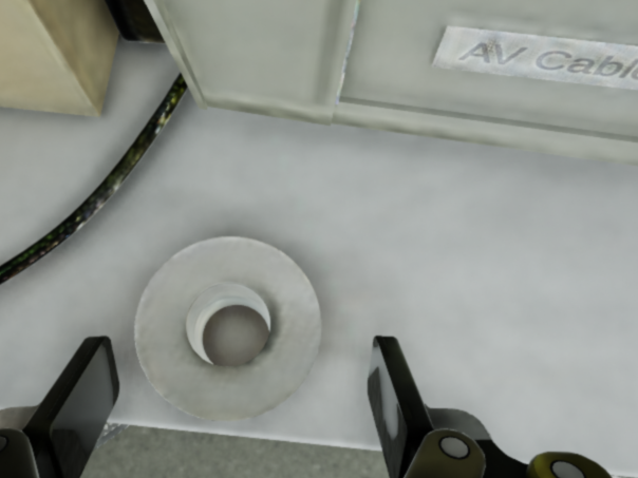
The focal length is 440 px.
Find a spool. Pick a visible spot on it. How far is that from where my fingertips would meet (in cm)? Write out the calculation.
Where the fingertips would meet: at (243, 344), depth ≈ 13.9 cm
Spool: at (161, 326), depth ≈ 12.0 cm
Ahead = object depth - fingertip depth = 12.0 - 13.9 = -1.9 cm
Right of the fingertips ≈ -2.1 cm
Down from the fingertips ≈ -0.8 cm
Total distance = √(ahead² + right² + down²) = √((-1.9)² + (-2.1)² + (-0.8)²) = 2.9 cm
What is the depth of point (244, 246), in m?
0.127
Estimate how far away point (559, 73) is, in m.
0.106
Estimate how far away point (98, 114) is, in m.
0.171
